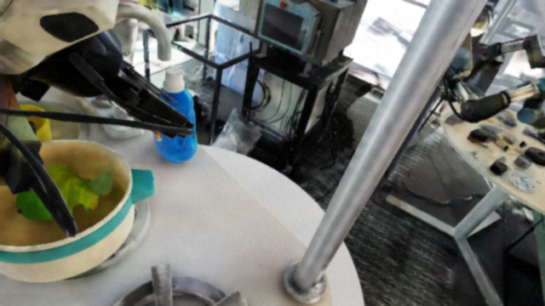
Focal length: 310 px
Q1. What depth does the camera see the black trolley @ [289, 59] at in cm?
A1. around 190.5 cm

Q2. What depth does the camera see the black block @ [479, 138] at in cm?
A2. around 153.9 cm

Q3. What depth does the camera see the spot at pixel [48, 21] at in cm?
A3. around 19.9 cm

